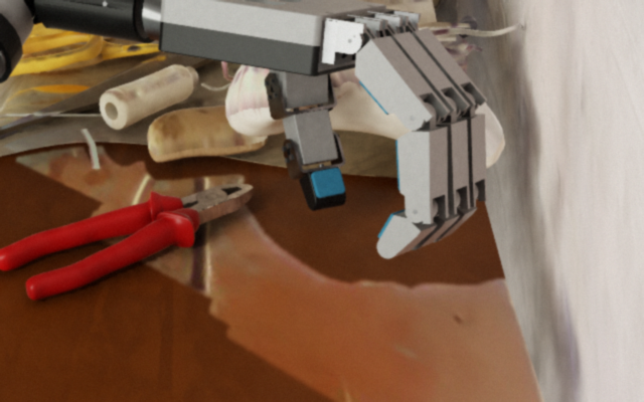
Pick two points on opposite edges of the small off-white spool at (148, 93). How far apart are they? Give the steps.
Actual size ≈ 2.7 cm
Edges: (141, 78), (157, 111)
Apparent size = √((157 − 141)² + (111 − 78)²) = 37 px
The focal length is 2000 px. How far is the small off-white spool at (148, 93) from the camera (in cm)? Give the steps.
Distance from the camera = focal length × actual size / apparent size = 2000 × 2.7 / 37 = 145.9 cm
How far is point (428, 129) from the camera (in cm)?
120.2
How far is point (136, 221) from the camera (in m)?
1.358
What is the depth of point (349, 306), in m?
1.290
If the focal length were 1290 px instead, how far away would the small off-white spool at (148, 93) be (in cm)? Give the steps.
Distance from the camera = focal length × actual size / apparent size = 1290 × 2.7 / 37 = 94.1 cm
